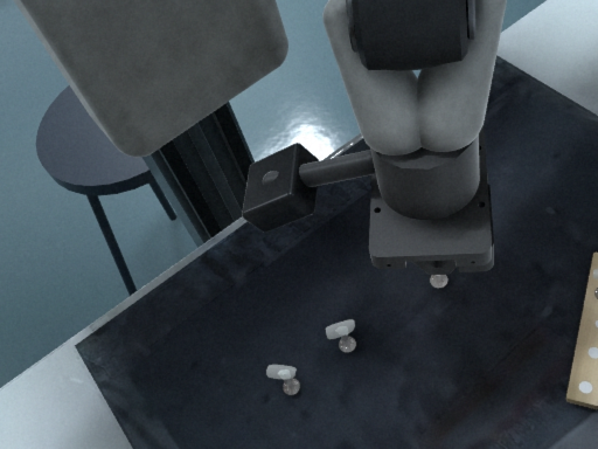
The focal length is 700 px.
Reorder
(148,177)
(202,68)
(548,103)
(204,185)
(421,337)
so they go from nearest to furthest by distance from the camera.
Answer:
1. (421,337)
2. (202,68)
3. (548,103)
4. (204,185)
5. (148,177)

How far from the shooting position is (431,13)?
1.022ft

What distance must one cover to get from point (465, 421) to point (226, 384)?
172 millimetres

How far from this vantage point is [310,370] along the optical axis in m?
0.508

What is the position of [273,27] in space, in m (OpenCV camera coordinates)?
(-0.020, -0.156, 0.558)

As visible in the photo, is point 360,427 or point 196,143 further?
point 196,143

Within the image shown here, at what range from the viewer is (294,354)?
518mm

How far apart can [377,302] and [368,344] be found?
3.5 cm

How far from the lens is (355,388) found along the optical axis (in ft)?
1.613

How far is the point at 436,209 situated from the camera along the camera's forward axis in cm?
37.9

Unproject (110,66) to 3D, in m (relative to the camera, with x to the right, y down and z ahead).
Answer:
(-0.132, -0.111, 0.492)

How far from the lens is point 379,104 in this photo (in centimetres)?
34.3

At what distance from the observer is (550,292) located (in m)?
0.500

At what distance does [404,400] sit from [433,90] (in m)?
0.232

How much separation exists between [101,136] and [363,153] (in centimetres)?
83.1

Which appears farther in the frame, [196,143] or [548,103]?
[196,143]

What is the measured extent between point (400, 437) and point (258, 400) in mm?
104

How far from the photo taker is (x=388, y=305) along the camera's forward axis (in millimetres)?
524

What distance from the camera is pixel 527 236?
53.1 cm

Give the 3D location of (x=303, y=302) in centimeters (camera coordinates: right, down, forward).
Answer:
(0.3, 6.0, 54.2)

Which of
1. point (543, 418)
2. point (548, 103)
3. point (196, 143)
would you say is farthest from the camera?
point (196, 143)

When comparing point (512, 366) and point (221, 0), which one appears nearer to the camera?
point (512, 366)

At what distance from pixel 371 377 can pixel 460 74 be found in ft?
0.794
